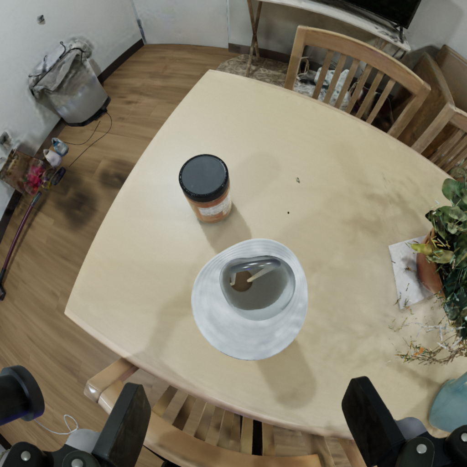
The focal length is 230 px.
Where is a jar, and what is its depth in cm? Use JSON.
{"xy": [203, 212], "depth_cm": 37.3}
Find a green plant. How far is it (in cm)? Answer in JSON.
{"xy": [445, 236], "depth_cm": 31.0}
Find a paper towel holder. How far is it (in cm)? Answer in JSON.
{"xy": [270, 262], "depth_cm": 13.5}
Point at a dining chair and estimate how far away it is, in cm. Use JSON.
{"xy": [324, 38], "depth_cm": 49.9}
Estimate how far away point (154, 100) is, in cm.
146.4
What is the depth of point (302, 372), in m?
0.362
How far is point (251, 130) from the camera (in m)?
0.493
